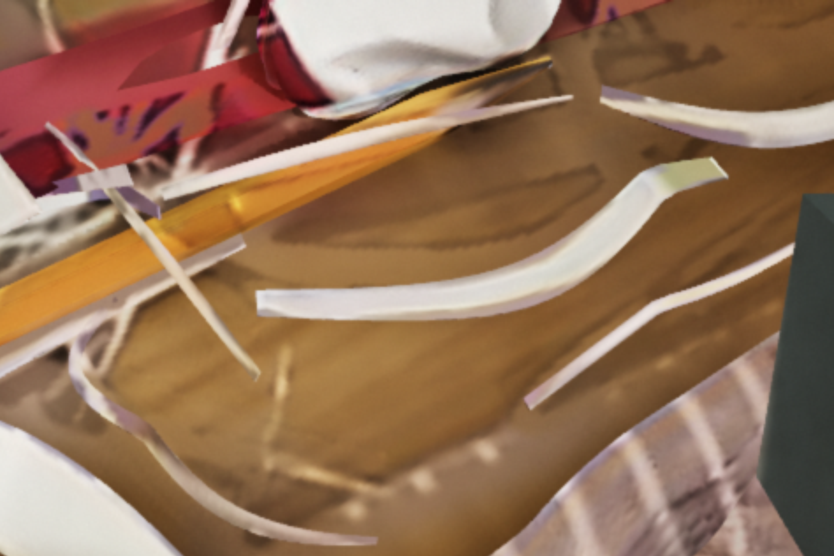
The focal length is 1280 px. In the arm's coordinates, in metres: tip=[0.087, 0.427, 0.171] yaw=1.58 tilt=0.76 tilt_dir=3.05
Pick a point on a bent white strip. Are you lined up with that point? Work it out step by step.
Bent white strip: at (451, 294)
Spot straight below the gripper: (250, 525)
Error right in the image ≈ 0.029 m
Error up in the image ≈ 0.034 m
Image right, in the arm's axes = (cos(yaw), sin(yaw)) = (cos(1.58), sin(1.58)) = (-0.009, 1.000)
Image up, in the arm's axes = (-sin(yaw), cos(yaw)) = (-1.000, -0.009)
Move = error right · image right + error up · image up = 0.029 · (-0.009, 1.000) + 0.034 · (-1.000, -0.009) = (-0.034, 0.029) m
New position = tip + move = (0.087, 0.427) + (-0.034, 0.029) = (0.053, 0.456) m
Length of the move = √((-0.034)² + 0.029²) = 0.045 m
Lined up (within 0.02 m)? 0.045 ≥ 0.02, so no
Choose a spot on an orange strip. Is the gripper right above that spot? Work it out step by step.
Orange strip: at (37, 298)
Spot straight below the gripper: (250, 525)
Error right in the image ≈ -0.028 m
Error up in the image ≈ 0.031 m
Image right, in the arm's axes = (cos(yaw), sin(yaw)) = (cos(1.58), sin(1.58)) = (-0.009, 1.000)
Image up, in the arm's axes = (-sin(yaw), cos(yaw)) = (-1.000, -0.009)
Move = error right · image right + error up · image up = -0.028 · (-0.009, 1.000) + 0.031 · (-1.000, -0.009) = (-0.031, -0.028) m
New position = tip + move = (0.087, 0.427) + (-0.031, -0.028) = (0.056, 0.399) m
Length of the move = √((-0.031)² + (-0.028)²) = 0.042 m
Lined up (within 0.02 m)? 0.042 ≥ 0.02, so no
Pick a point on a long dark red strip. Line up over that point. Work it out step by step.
Long dark red strip: at (4, 99)
Spot straight below the gripper: (250, 525)
Error right in the image ≈ -0.034 m
Error up in the image ≈ 0.063 m
Image right, in the arm's axes = (cos(yaw), sin(yaw)) = (cos(1.58), sin(1.58)) = (-0.009, 1.000)
Image up, in the arm's axes = (-sin(yaw), cos(yaw)) = (-1.000, -0.009)
Move = error right · image right + error up · image up = -0.034 · (-0.009, 1.000) + 0.063 · (-1.000, -0.009) = (-0.063, -0.035) m
New position = tip + move = (0.087, 0.427) + (-0.063, -0.035) = (0.024, 0.392) m
Length of the move = √((-0.063)² + (-0.035)²) = 0.072 m
Lined up to begin with (within 0.02 m)? 0.072 ≥ 0.02, so no
